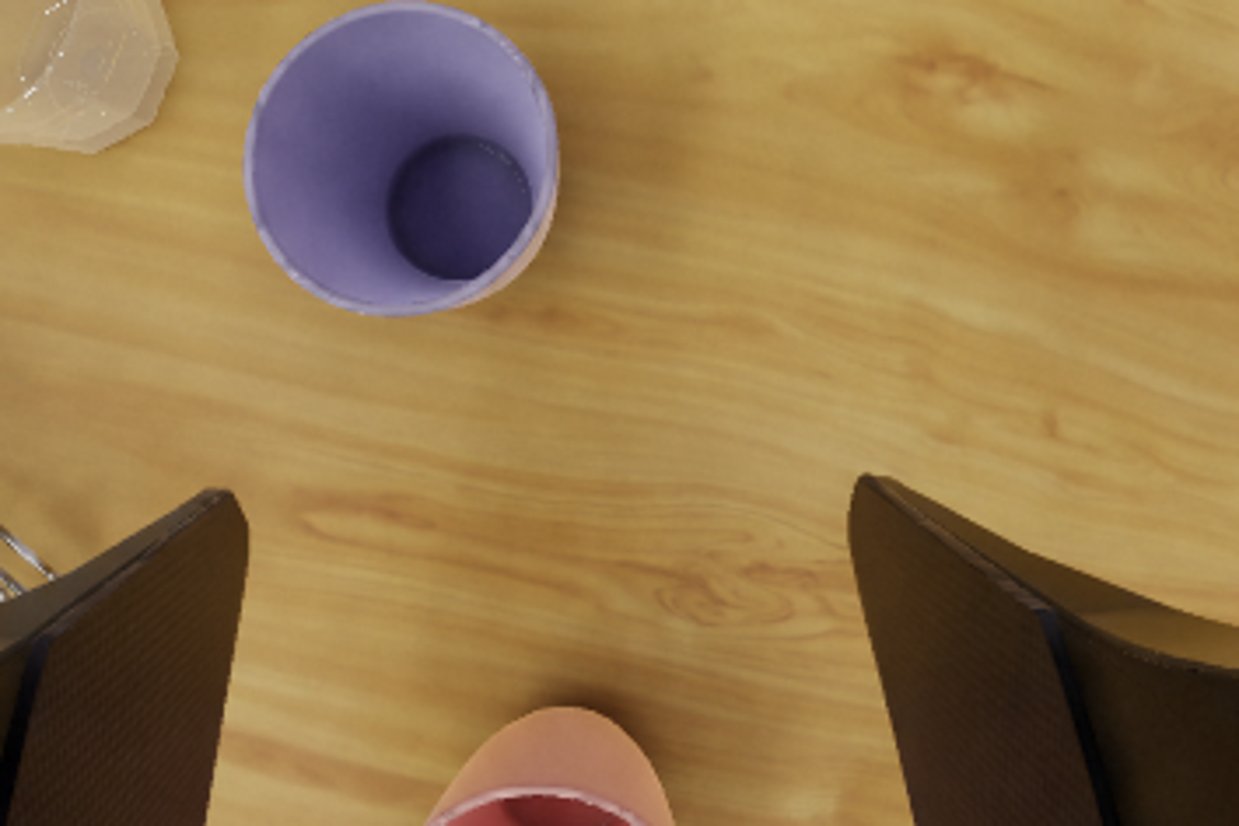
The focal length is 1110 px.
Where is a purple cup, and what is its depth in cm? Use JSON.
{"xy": [386, 162], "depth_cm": 35.5}
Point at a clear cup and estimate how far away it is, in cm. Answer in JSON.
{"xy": [64, 5], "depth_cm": 36.4}
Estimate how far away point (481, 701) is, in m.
0.372
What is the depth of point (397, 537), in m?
0.372
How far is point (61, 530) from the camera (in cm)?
37.8
